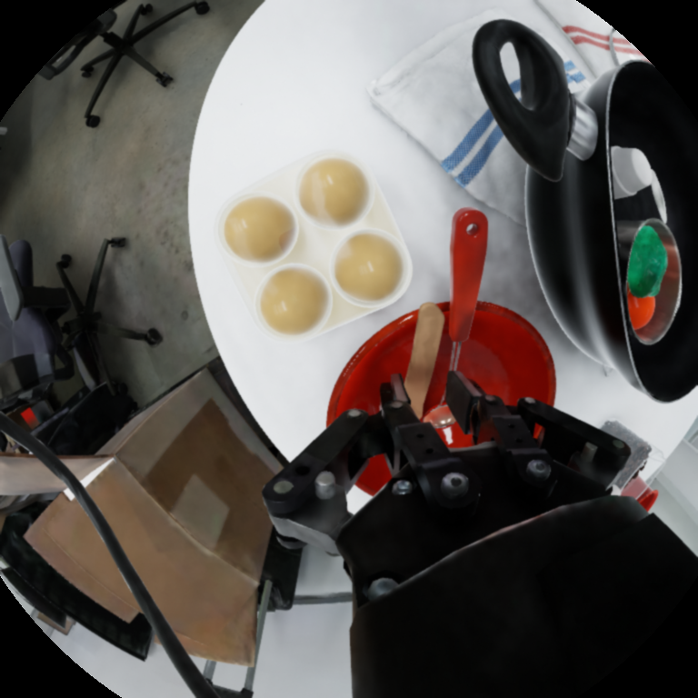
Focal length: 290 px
lens-to-desk chair at (34, 312) distance (metres):
0.430
camera depth of the spot at (435, 174) (metres):
0.170
the spot at (72, 229) or the wooden spoon at (428, 341) in front:
wooden spoon at (428, 341)
straight-line distance the wooden spoon at (428, 341) to the spot at (416, 532) (metres):
0.116
the spot at (416, 532) observed depth (metres):
0.059
the spot at (129, 523) camera depth (metres):
0.204
